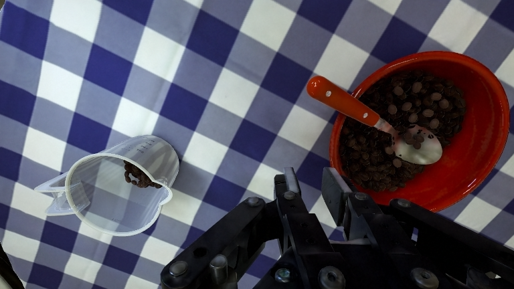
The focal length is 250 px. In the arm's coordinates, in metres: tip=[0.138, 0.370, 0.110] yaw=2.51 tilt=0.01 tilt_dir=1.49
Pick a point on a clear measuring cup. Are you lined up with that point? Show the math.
Clear measuring cup: pixel (88, 184)
Going straight down, the gripper lands at: (287, 130)
Offset right in the picture ≈ -0.199 m
Offset up in the picture ≈ -0.036 m
Picture right, in the arm's axes = (cos(yaw), sin(yaw)) = (cos(2.51), sin(2.51)) = (-0.807, 0.590)
Picture up, in the arm's axes = (-sin(yaw), cos(yaw)) = (-0.590, -0.807)
Move = offset right · picture right + offset up · picture up = -0.199 · (-0.807, 0.590) + (-0.036) · (-0.590, -0.807) = (0.182, -0.088) m
New position = tip + move = (0.138, 0.370) + (0.182, -0.088) = (0.320, 0.282) m
Distance to move = √(0.182² + (-0.088)²) = 0.202 m
Lined up (within 0.02 m)? 0.202 ≥ 0.02, so no
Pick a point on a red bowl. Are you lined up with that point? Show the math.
Red bowl: pixel (481, 122)
Going straight down, the gripper lands at: (287, 130)
Offset right in the picture ≈ 0.183 m
Offset up in the picture ≈ 0.020 m
Picture right, in the arm's axes = (cos(yaw), sin(yaw)) = (cos(2.51), sin(2.51)) = (-0.807, 0.590)
Picture up, in the arm's axes = (-sin(yaw), cos(yaw)) = (-0.590, -0.807)
Move = offset right · picture right + offset up · picture up = 0.183 · (-0.807, 0.590) + 0.020 · (-0.590, -0.807) = (-0.159, 0.092) m
New position = tip + move = (0.138, 0.370) + (-0.159, 0.092) = (-0.021, 0.462) m
Distance to move = √((-0.159)² + 0.092²) = 0.184 m
Lined up (within 0.02 m)? 0.184 ≥ 0.02, so no
